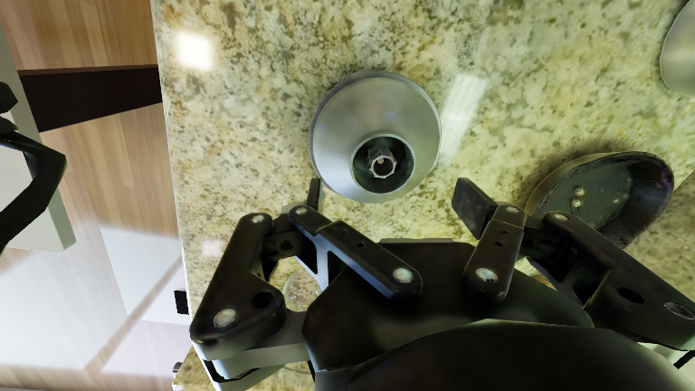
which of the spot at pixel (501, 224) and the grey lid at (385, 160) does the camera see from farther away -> grey lid at (385, 160)
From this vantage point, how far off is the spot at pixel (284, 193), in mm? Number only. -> 308
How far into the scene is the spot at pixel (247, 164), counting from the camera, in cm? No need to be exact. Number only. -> 29
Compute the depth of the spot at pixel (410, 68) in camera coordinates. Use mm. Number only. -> 243
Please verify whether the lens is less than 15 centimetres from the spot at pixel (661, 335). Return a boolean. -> True
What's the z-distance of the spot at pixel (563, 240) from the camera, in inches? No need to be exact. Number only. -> 4
